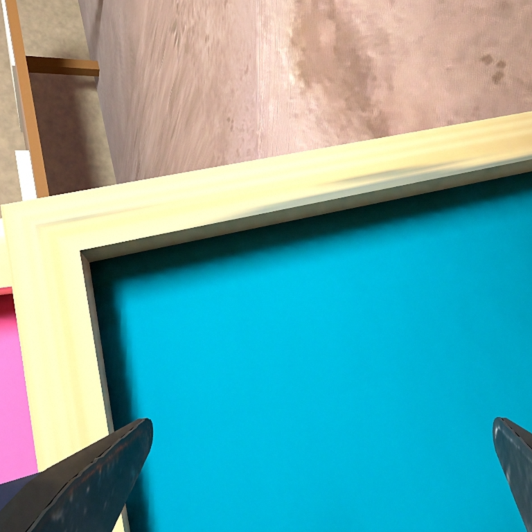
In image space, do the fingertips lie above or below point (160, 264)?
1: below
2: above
1: below
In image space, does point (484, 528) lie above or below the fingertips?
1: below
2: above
1: below
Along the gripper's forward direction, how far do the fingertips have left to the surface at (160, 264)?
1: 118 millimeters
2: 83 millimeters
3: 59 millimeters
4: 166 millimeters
4: 166 millimeters
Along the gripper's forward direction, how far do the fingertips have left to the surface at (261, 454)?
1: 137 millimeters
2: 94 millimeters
1: 137 millimeters
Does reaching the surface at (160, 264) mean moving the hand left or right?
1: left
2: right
1: left
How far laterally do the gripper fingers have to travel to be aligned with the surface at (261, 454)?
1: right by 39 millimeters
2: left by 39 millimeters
2: left by 39 millimeters
